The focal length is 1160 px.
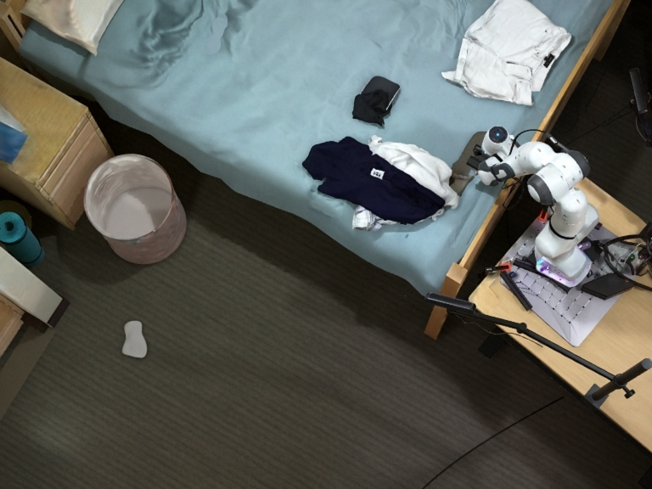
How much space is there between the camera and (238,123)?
464.3 cm

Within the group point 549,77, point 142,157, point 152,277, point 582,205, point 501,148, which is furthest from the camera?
point 152,277

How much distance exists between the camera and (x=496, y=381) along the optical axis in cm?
517.7

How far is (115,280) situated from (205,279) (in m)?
0.413

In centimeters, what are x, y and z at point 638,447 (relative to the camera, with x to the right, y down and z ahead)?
(135.5, 88.1, 502.2)

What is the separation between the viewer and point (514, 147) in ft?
13.796

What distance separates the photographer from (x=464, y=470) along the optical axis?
5082mm

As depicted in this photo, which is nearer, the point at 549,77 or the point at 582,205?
the point at 582,205

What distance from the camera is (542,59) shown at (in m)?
4.617

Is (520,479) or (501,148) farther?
(520,479)

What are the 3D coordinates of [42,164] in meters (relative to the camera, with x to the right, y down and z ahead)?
(-1.150, -0.325, 4.694)

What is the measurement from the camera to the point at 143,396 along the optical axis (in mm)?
5180

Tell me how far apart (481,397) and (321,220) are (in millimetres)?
1155

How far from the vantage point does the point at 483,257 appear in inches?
209.38

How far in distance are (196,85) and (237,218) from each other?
876 mm

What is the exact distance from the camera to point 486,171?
417.7cm

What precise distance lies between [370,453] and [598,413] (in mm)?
1010
